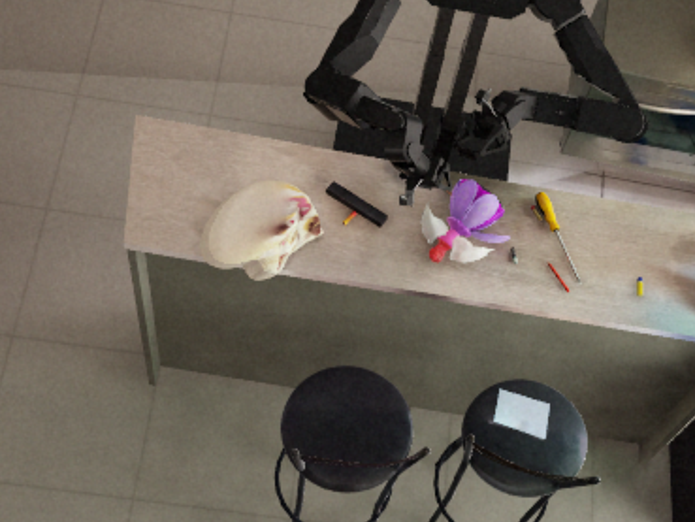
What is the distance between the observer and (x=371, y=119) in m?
2.721

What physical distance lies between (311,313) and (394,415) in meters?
0.441

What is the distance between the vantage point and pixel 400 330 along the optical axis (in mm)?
3317

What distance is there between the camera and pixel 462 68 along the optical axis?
334.6 centimetres

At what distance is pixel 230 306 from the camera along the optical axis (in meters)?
3.332

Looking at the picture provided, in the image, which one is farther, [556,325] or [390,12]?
[556,325]

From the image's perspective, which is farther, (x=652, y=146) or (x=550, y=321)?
(x=652, y=146)

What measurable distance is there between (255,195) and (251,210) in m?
0.050

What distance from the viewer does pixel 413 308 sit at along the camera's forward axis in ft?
10.433

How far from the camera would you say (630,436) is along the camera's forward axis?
148.55 inches

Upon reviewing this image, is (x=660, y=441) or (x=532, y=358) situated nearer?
(x=532, y=358)

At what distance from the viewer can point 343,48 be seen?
2851mm

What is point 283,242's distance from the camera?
284.2 cm

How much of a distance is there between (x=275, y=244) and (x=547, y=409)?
85.4 cm

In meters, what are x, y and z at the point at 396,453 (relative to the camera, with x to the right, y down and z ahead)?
(0.125, 0.492, 2.972)

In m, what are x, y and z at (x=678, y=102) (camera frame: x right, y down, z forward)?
(1.073, -0.513, 3.749)

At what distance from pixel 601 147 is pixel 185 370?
1615 millimetres
